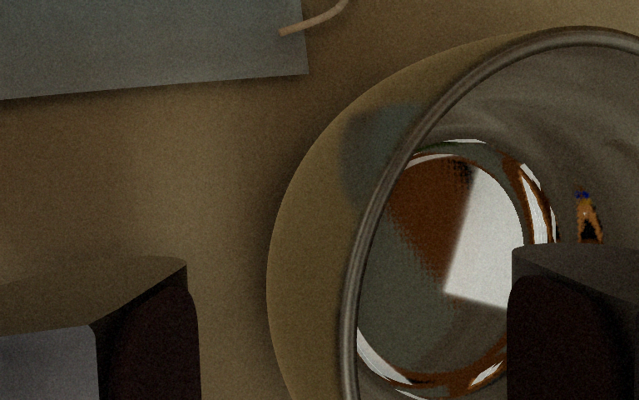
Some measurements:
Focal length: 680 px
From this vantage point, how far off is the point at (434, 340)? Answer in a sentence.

Seen from the camera, the point at (434, 340) lies at a depth of 18.0 centimeters.

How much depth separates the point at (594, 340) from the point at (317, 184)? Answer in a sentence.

Subtracting the depth of the point at (594, 340) from that of the point at (317, 184) gives 4.4 centimeters.

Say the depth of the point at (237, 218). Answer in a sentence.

Looking through the camera, the point at (237, 218) is about 16.9 centimeters away.

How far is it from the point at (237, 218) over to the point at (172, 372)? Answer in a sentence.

The actual distance between the point at (237, 218) and the point at (172, 372) is close to 7.3 centimeters.

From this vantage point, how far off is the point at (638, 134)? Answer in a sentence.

The camera sees the point at (638, 134) at a depth of 16.3 centimeters.

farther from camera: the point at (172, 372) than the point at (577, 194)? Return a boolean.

False

